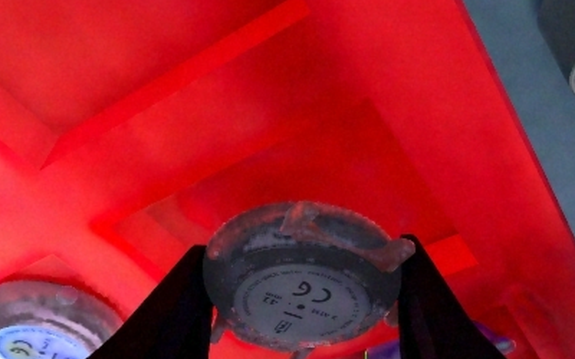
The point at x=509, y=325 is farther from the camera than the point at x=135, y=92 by 47 millimetres.
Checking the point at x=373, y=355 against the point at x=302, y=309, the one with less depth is the point at x=302, y=309.
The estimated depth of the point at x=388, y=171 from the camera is 130 millimetres.
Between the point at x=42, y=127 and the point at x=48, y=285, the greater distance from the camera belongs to the point at x=48, y=285.
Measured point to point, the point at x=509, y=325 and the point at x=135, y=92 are 125 millimetres apart.
